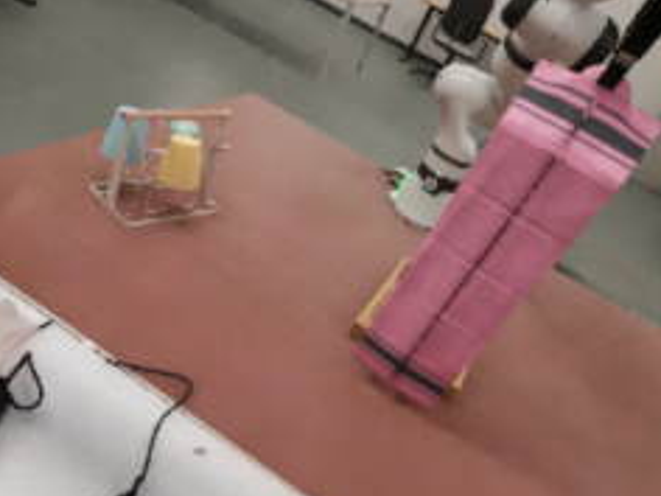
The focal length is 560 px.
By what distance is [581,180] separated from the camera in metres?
0.69

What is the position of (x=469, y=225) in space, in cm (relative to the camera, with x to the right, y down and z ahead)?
(18.5, -2.6, 76.1)

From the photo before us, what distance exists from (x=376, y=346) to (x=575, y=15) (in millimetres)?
676

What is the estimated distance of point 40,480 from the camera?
57.4 cm

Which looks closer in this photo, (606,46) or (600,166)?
(600,166)

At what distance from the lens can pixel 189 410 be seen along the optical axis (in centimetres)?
72.6

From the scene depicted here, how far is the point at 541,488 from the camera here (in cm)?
88.8

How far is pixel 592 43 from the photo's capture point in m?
1.03

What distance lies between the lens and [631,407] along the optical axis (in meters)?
1.21

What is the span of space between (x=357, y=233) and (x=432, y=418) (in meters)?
0.53

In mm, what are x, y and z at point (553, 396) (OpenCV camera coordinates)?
(445, 302, 1119)

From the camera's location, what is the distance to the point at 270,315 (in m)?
0.96

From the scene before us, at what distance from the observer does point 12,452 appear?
58.5cm

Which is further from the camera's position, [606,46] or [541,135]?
[606,46]

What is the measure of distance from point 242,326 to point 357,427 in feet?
0.80

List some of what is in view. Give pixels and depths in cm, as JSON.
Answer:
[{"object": "hand towel", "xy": [502, 228], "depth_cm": 74.3}, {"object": "yellow cup", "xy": [175, 161], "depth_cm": 98.9}]

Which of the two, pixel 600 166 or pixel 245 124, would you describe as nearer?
pixel 600 166

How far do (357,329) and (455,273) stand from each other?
256 mm
